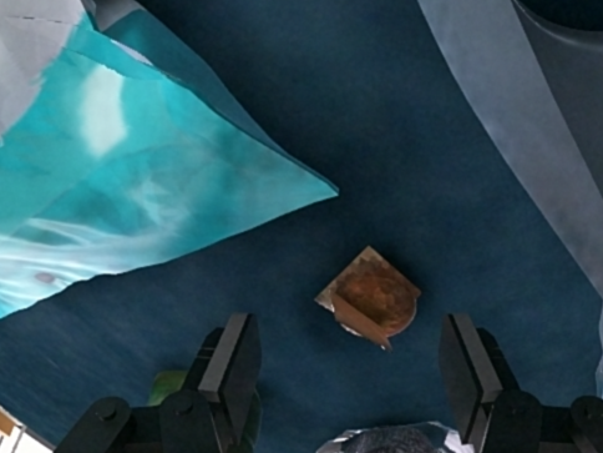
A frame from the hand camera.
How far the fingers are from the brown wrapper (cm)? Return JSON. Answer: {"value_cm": 1.6}
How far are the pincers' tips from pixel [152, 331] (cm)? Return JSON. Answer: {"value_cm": 10.3}
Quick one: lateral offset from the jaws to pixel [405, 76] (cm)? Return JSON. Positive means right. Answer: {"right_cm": 1.5}
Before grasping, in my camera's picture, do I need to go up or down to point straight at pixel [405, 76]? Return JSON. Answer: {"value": "up"}
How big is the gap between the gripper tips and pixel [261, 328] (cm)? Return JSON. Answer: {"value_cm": 5.2}
